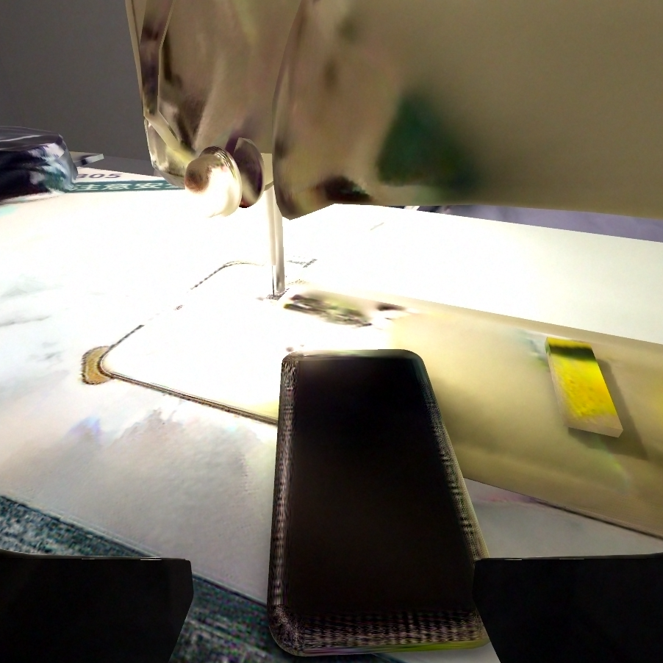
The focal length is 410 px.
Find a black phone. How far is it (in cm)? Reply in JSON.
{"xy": [349, 589], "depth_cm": 15.0}
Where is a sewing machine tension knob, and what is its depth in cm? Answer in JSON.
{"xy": [214, 170], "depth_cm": 17.2}
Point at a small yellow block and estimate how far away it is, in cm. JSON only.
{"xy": [583, 398], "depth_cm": 24.0}
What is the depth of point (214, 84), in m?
0.182
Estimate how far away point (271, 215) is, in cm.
28.3
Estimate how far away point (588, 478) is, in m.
0.204
